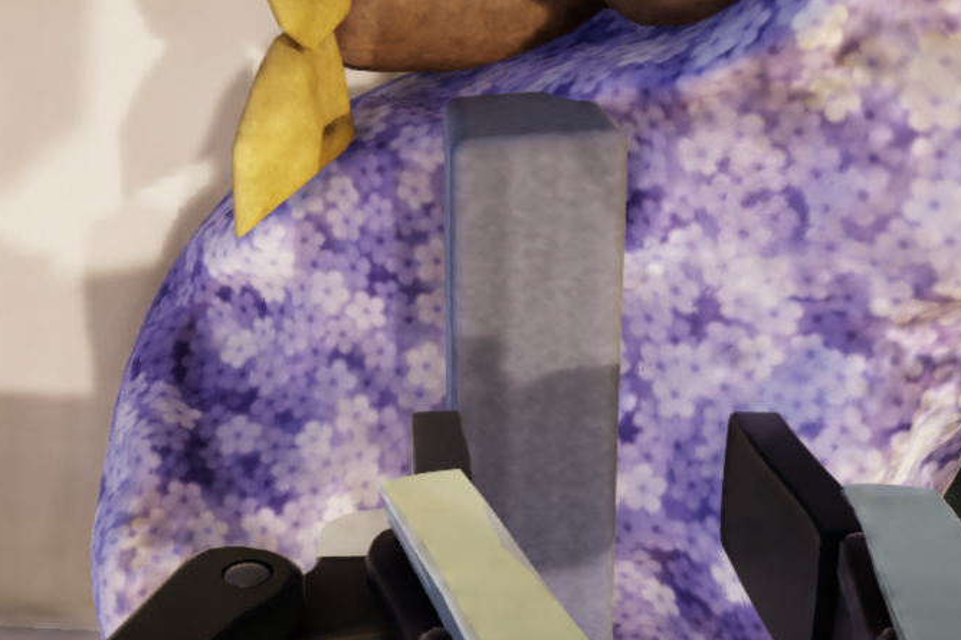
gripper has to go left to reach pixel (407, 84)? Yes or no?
yes

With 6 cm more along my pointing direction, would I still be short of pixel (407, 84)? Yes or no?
yes

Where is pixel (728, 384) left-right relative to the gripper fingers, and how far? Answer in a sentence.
With respect to the gripper tips, the lateral displacement of pixel (728, 384) is 3.5 cm right.

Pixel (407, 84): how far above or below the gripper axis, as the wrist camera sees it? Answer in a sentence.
In the eye-in-hand camera, the up/down gap between the gripper's aim and pixel (407, 84) is 4.7 cm up.

